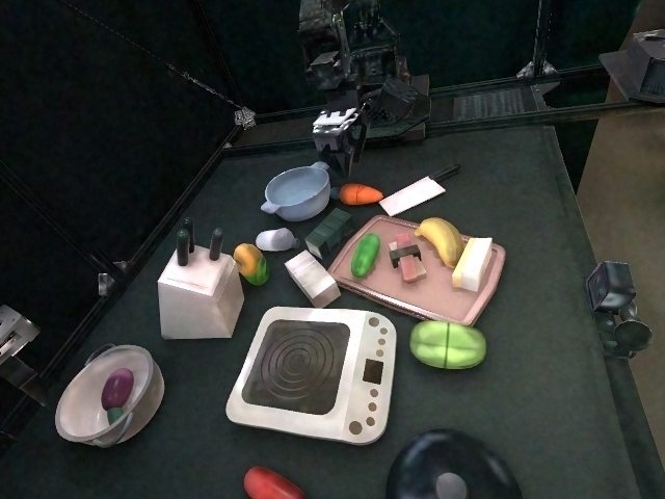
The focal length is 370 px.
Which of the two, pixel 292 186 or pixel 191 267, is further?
pixel 292 186

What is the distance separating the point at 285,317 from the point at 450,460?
0.818 ft

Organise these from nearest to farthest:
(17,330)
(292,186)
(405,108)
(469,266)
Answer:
(17,330), (469,266), (405,108), (292,186)

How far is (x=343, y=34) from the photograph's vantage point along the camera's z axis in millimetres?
485

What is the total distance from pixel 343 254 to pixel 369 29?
0.44 meters

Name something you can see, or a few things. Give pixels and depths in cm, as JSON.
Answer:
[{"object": "dark green box", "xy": [330, 239], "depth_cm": 58.9}, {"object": "white kitchen appliance", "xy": [290, 367], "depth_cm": 43.1}, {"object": "light blue container", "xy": [296, 193], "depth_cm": 73.9}, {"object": "white box", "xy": [315, 272], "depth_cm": 53.4}, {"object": "round white container", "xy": [71, 414], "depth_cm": 46.3}, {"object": "white flat utensil", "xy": [414, 190], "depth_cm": 64.9}]

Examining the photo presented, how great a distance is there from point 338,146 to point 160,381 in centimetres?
39.6

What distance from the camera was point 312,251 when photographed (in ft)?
1.98

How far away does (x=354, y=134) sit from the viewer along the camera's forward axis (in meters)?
0.78

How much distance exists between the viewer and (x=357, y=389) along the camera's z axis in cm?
39.5

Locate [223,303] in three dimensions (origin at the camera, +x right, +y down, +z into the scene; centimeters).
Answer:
(-14.5, 7.1, 48.7)

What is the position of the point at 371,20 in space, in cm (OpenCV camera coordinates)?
(7.3, -43.0, 68.6)

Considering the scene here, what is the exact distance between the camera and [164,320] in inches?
20.41

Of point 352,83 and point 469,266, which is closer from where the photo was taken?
point 469,266

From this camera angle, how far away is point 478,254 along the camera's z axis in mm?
469

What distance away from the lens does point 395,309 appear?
487 millimetres

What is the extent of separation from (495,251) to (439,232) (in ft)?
0.26

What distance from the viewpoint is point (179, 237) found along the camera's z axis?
42.8 centimetres
